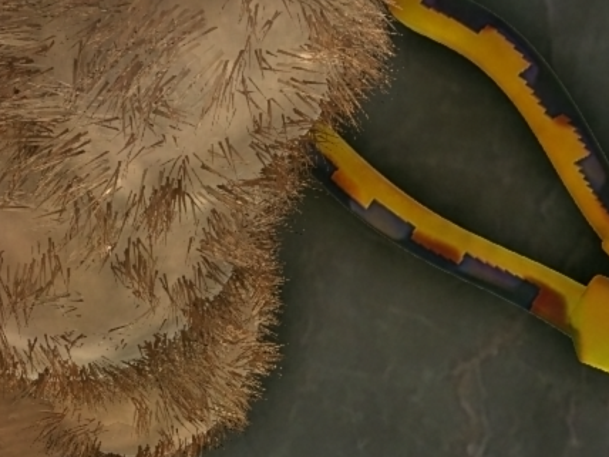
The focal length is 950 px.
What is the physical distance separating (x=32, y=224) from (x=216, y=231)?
0.027 m

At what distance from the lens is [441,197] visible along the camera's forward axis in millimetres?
222

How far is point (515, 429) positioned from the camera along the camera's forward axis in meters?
0.212

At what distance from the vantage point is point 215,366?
192mm

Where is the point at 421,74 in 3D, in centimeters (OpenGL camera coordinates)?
(2.8, 3.7, -22.7)

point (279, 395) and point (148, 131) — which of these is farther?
point (279, 395)

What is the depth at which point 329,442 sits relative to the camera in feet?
0.746

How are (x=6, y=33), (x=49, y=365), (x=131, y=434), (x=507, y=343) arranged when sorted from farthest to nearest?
(x=507, y=343) > (x=131, y=434) > (x=49, y=365) > (x=6, y=33)

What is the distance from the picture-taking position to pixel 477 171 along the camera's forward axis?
8.65 inches

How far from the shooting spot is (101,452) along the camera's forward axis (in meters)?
0.206

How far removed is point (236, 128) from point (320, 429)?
12.9 cm

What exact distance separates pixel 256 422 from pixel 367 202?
0.208 feet

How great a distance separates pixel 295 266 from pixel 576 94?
0.078 metres

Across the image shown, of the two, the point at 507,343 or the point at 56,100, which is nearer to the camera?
the point at 56,100

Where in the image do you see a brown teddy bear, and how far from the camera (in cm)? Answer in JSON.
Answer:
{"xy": [110, 71], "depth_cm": 10.7}

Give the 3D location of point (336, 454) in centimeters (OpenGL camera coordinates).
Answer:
(0.8, -5.4, -22.7)

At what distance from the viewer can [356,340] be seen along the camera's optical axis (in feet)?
0.745

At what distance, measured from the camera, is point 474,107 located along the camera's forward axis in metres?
0.221
